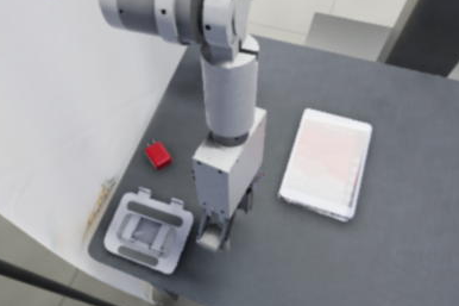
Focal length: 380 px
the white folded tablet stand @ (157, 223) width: 0.143 meters
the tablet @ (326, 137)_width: 0.132 meters
